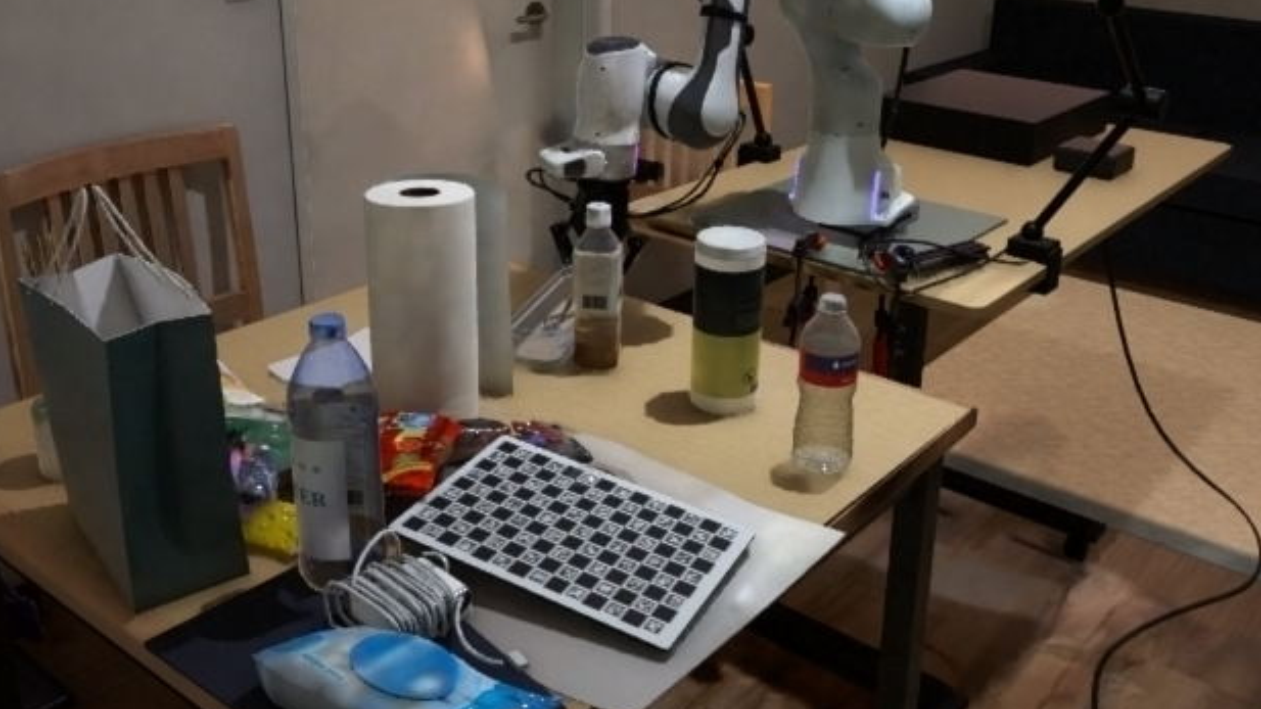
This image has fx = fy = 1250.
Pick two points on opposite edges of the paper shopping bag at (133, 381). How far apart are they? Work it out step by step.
True size ~ 33.8 cm
Endpoints: (105, 257), (182, 598)
Size in the image = sqrt((182 - 105)**2 + (598 - 257)**2) = 350 px
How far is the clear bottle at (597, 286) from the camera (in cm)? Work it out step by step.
True size ~ 18.9 cm
Endpoints: (597, 227), (597, 369)
Size in the image = 369 - 227 = 142 px
Depth = focal length * true size / size in the image = 1250 * 18.9 / 142 = 166.4 cm
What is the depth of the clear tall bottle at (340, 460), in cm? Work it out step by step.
True size ~ 7.7 cm
Endpoints: (292, 465), (382, 457)
Size in the image = sqrt((382 - 292)**2 + (465 - 457)**2) = 90 px
Depth = focal length * true size / size in the image = 1250 * 7.7 / 90 = 106.9 cm
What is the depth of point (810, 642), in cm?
218.4
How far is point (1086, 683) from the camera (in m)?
2.235
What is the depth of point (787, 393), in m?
1.580
